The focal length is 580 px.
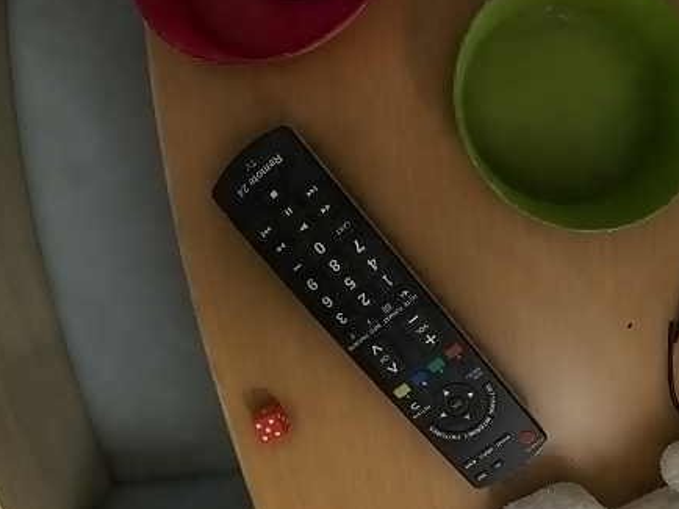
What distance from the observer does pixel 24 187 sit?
55.3cm

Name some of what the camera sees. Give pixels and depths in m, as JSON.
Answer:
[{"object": "black remote control", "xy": [291, 205], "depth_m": 0.263}, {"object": "green bowl", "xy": [632, 94], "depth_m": 0.260}]

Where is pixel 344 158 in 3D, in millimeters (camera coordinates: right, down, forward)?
(2, -47, 283)

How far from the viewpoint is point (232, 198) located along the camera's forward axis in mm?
268

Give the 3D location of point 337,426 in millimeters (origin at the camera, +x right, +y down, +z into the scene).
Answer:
(-3, 94, 309)

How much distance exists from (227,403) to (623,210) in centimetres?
23.0

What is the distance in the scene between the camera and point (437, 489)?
0.31m

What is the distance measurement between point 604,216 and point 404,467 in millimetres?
177

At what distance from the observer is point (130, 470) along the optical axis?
601 millimetres

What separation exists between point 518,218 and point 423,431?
11.8cm

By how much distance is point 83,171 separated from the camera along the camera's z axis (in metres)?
0.55

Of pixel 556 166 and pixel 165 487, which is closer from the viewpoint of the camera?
pixel 556 166

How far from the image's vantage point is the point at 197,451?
587 mm

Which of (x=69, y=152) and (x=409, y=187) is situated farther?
(x=69, y=152)

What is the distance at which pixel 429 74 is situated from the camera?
272mm

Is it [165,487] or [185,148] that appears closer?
[185,148]

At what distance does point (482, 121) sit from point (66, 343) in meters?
0.51

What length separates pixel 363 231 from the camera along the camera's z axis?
0.26 metres
